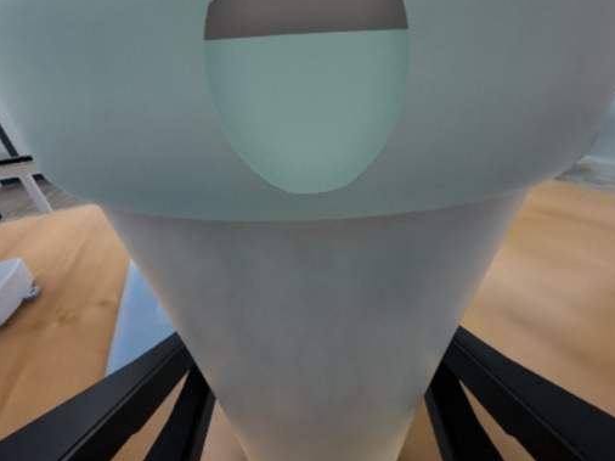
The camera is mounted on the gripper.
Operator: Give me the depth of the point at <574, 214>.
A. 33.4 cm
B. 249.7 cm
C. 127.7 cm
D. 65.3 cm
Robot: A
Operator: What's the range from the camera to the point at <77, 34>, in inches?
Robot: 0.6 in
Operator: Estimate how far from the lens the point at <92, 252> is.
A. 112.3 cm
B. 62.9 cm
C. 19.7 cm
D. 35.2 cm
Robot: D
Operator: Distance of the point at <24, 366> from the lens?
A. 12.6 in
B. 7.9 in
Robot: B
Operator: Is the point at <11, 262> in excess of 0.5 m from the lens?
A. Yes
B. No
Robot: B
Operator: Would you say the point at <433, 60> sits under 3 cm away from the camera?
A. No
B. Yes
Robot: B
